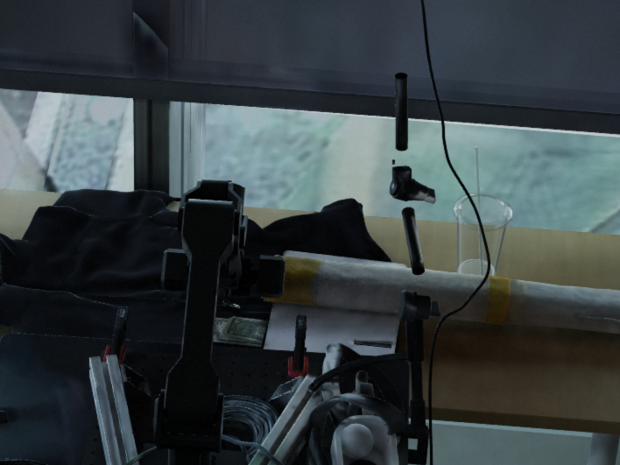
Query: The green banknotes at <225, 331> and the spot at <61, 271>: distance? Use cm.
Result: 30 cm
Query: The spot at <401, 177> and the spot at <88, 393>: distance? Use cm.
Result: 54 cm
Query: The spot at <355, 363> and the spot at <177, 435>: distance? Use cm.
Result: 32 cm
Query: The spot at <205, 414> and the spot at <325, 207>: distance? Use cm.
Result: 85 cm
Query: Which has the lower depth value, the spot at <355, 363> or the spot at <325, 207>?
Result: the spot at <355, 363>
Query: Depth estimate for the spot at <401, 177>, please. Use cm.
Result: 325 cm
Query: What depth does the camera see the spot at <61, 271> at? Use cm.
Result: 367 cm
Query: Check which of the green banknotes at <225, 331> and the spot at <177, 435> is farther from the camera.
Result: the green banknotes at <225, 331>
